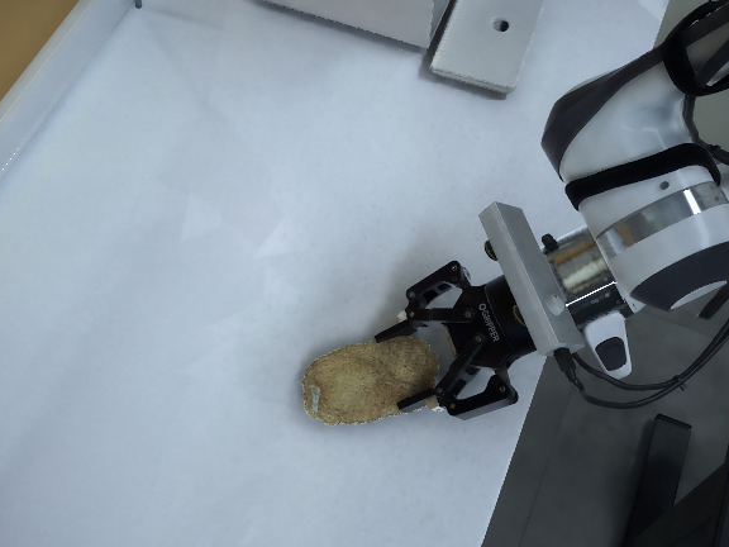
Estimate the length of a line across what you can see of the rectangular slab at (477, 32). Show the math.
Actual size: about 10.1 cm
Endpoints: (445, 22), (527, 50)
Apparent size = sqrt((527 - 445)^2 + (50 - 22)^2) = 87 px
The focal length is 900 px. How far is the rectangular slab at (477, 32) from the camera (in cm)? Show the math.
Distance = focal length * actual size / apparent size = 900 * 10.1 / 87 = 104.5 cm
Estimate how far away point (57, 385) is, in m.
0.854
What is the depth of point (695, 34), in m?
0.568
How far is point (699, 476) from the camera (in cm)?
168.9
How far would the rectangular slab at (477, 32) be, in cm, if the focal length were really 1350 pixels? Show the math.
Distance = focal length * actual size / apparent size = 1350 * 10.1 / 87 = 156.7 cm
